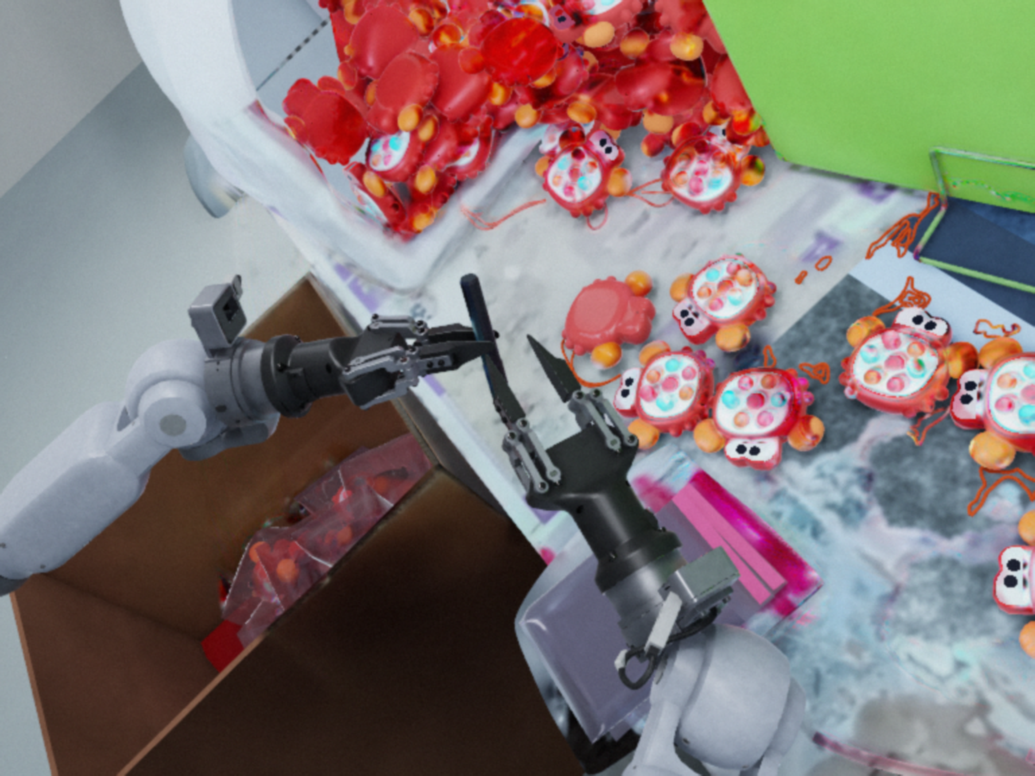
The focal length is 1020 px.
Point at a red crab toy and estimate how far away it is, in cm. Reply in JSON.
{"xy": [717, 290], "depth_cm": 99.7}
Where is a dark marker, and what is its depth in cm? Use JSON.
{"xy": [477, 309], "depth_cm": 80.0}
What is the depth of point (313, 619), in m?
1.08
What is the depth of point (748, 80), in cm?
98.3
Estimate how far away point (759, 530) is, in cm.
87.4
